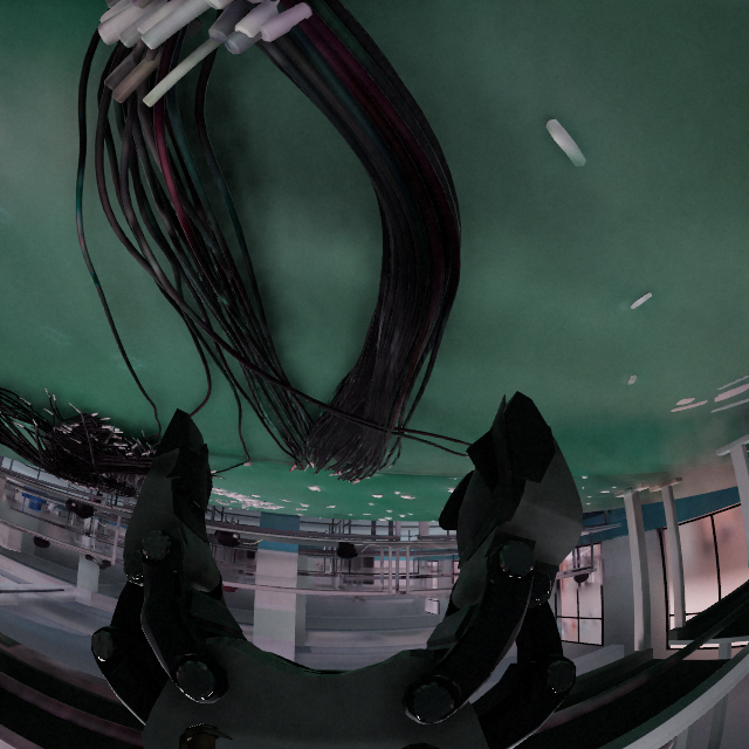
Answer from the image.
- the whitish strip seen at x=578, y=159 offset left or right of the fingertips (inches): right 4
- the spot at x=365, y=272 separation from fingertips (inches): 3
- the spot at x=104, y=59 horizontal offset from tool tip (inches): left 3
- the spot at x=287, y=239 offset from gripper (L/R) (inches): left 1
